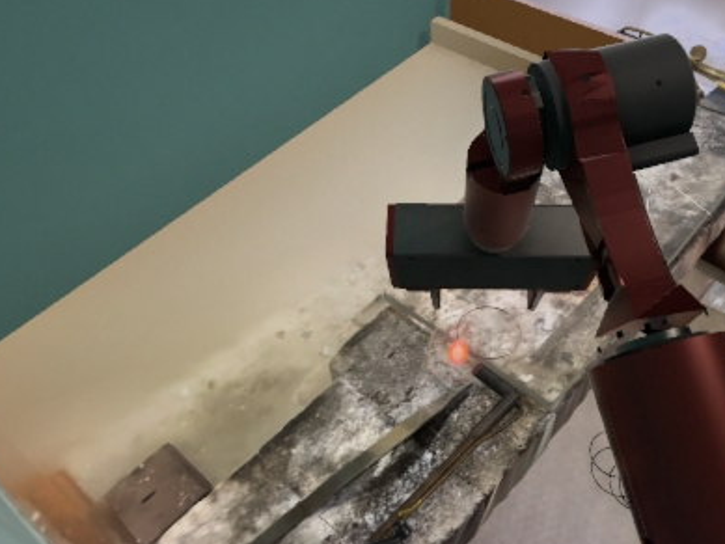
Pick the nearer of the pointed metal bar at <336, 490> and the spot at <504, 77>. The spot at <504, 77>.
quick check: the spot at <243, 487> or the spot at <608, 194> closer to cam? The spot at <608, 194>.
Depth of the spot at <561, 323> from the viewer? 66.5 centimeters.
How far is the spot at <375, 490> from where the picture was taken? 58.1 centimeters.
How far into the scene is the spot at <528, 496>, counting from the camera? 76.3 centimeters.
